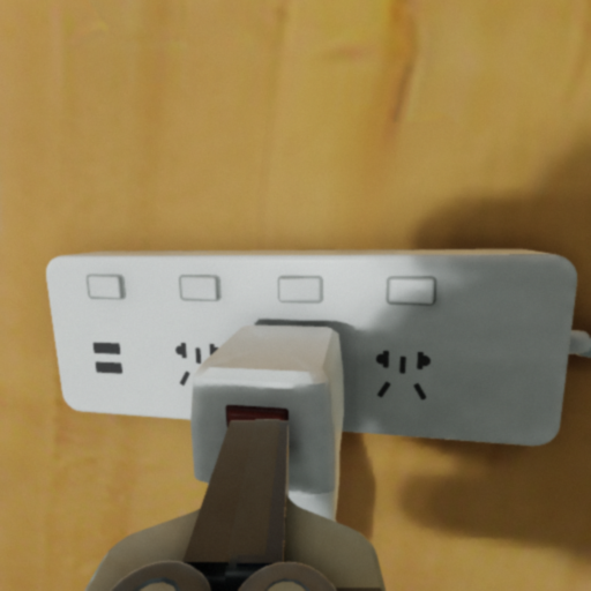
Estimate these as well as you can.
range delta the white power strip at x=470, y=380 minus the spot at x=204, y=378: 4 cm
range delta the spot at x=177, y=366 minus the spot at x=513, y=266: 3 cm
range delta the spot at x=457, y=374 minus the spot at x=312, y=373: 5 cm
range delta the spot at x=61, y=300 minus the spot at x=529, y=312: 3 cm
the spot at x=204, y=378 ↔ the white power strip at x=470, y=380 distance: 10 cm
spatial distance the spot at x=312, y=373 to the spot at x=529, y=312: 9 cm
